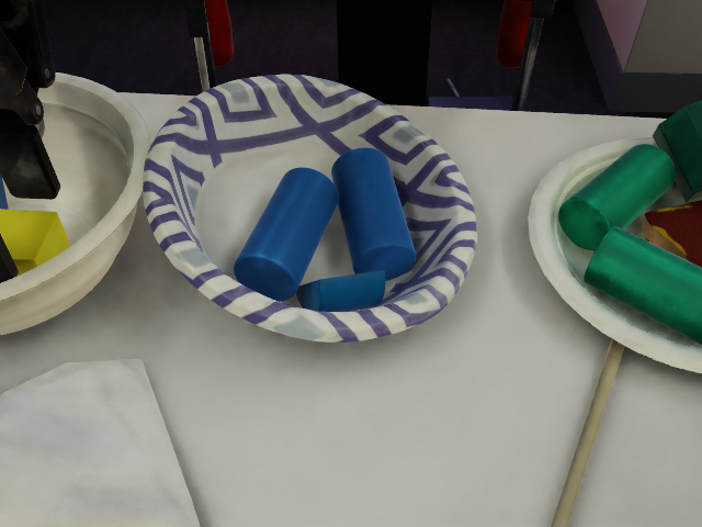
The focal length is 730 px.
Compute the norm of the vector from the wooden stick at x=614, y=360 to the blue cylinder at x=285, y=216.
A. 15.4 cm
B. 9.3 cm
A.
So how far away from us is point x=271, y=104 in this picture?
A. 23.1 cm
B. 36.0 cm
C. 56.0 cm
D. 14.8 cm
B.
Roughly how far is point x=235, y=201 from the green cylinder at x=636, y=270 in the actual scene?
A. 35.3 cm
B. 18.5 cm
B.
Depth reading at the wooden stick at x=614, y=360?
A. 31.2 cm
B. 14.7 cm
A.
